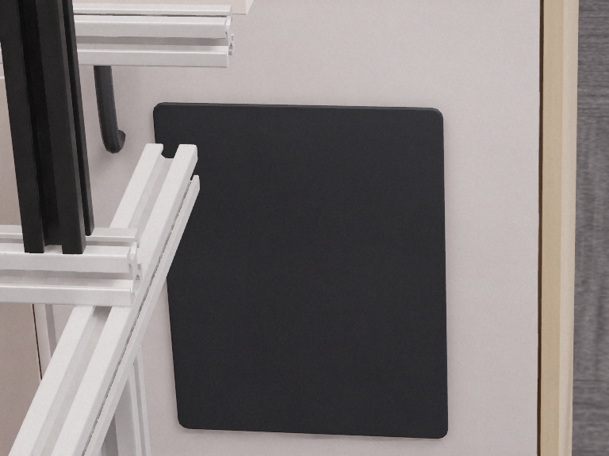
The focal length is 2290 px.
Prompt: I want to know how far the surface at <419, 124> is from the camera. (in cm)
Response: 116.3

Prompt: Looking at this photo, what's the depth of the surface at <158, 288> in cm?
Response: 81.3

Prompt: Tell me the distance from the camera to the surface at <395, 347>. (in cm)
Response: 122.8

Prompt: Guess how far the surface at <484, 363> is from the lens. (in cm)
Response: 122.8

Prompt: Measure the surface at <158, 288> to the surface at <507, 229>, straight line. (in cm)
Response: 40.7

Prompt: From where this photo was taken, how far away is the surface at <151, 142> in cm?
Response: 119.1

